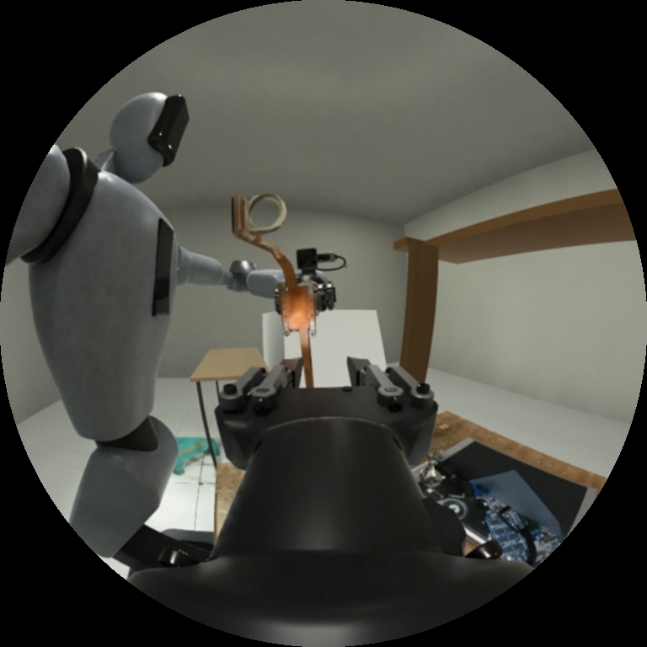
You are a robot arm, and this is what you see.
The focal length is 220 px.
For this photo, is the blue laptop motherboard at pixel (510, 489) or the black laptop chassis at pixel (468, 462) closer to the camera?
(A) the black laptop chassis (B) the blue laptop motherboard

B

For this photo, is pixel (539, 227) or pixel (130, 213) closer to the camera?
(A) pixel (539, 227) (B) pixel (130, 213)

B

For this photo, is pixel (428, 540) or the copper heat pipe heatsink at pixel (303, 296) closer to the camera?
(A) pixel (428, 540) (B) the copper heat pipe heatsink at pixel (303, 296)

A

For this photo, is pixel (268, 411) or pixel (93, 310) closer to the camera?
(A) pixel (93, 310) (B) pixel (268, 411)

B

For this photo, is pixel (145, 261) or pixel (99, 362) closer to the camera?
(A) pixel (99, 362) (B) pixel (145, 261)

A

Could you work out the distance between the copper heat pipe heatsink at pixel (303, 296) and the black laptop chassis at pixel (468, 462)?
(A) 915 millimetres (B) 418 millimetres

B

